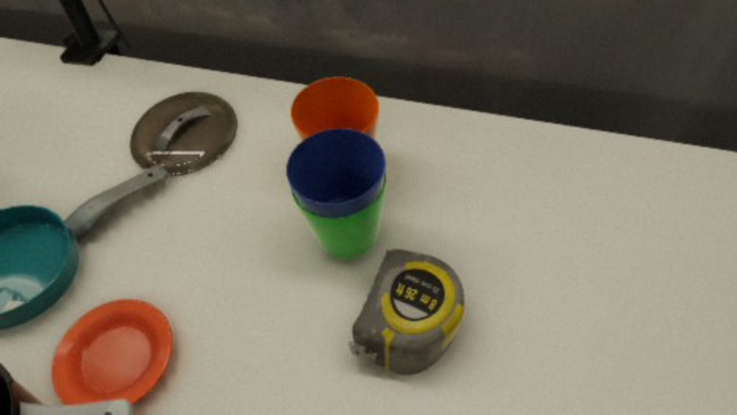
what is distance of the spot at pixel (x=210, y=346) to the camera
0.507m
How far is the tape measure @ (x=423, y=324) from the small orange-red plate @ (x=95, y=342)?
0.276m
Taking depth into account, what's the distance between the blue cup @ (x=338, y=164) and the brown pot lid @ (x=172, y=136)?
0.201m
